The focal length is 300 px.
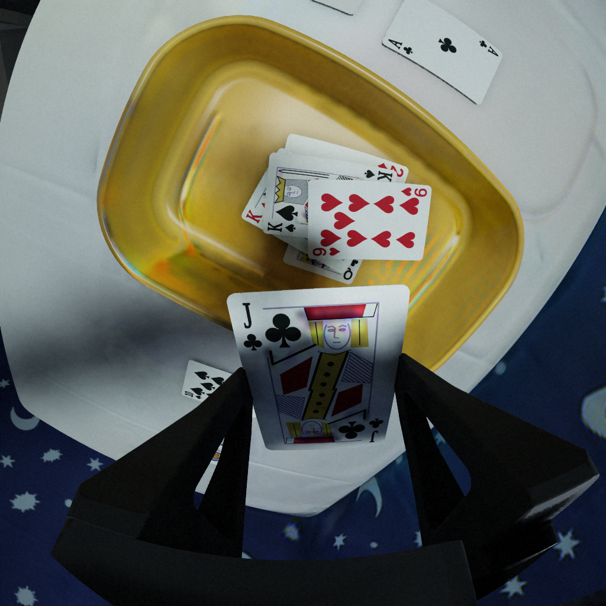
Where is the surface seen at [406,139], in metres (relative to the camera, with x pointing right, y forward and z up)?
(0.066, 0.167, 0.104)

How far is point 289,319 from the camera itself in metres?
0.095

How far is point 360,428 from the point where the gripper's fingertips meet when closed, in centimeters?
3.6

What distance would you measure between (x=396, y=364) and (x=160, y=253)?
6.57 inches

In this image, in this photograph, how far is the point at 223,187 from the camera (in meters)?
0.200

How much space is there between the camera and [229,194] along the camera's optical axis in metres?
0.203

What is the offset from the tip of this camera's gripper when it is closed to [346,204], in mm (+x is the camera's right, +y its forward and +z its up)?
(22, 83, 93)

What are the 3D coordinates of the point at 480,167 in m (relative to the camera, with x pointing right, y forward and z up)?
(0.098, 0.136, 0.075)

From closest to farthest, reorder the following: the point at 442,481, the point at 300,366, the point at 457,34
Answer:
the point at 442,481 → the point at 300,366 → the point at 457,34

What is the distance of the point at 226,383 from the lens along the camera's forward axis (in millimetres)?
94

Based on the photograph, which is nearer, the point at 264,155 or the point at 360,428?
the point at 360,428

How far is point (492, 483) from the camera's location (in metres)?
0.042

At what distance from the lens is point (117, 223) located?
16.1cm

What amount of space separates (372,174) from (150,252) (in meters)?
0.158

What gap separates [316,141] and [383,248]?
0.088 m

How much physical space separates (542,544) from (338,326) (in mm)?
85

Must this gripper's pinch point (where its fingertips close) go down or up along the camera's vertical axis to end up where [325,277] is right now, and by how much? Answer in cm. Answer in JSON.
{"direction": "up", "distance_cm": 4.6}

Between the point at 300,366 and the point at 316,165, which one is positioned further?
the point at 316,165

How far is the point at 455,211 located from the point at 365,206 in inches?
3.02

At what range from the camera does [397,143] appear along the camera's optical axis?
179 millimetres

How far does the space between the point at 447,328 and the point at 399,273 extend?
5.8 centimetres

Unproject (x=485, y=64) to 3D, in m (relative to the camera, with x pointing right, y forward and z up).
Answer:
(0.137, 0.148, 0.179)

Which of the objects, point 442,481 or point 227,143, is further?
point 227,143

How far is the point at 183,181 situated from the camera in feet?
0.643

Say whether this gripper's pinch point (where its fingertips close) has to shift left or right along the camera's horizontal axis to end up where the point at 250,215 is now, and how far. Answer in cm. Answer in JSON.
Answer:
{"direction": "left", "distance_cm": 4.4}

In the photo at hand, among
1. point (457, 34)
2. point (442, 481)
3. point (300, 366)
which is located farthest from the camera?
point (457, 34)

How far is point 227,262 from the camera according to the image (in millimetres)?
223
